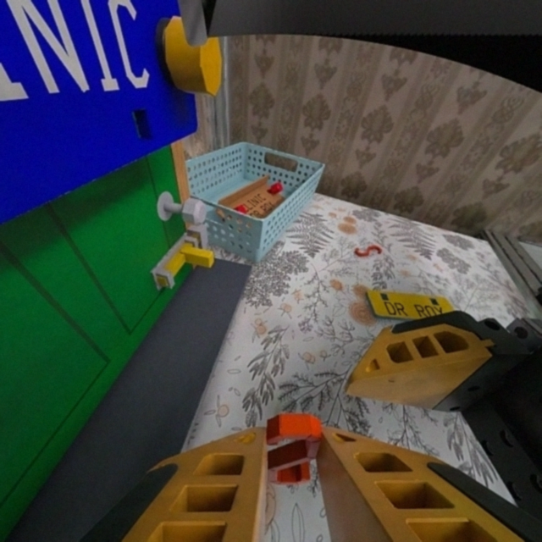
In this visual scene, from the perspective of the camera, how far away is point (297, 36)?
442 millimetres

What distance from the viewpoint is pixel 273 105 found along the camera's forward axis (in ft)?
1.739

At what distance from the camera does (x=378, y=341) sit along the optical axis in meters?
0.114

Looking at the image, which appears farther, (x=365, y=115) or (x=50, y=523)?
(x=365, y=115)

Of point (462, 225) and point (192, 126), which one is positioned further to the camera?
point (462, 225)

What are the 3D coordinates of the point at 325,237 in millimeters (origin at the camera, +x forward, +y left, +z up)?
(416, -105, 65)

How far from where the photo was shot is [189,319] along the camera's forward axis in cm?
23.6

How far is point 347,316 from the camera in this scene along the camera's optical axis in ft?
0.937

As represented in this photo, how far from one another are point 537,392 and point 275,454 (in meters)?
0.116

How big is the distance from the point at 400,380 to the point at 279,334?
161 millimetres

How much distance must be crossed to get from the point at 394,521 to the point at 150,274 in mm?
211

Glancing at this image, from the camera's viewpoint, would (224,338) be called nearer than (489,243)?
Yes

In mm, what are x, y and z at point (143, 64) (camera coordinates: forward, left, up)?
(89, 53, 85)

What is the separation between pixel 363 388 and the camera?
10.8 centimetres

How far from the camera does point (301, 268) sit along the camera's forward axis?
1.124 ft

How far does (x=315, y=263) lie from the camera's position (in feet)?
1.166

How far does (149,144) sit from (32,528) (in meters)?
0.228
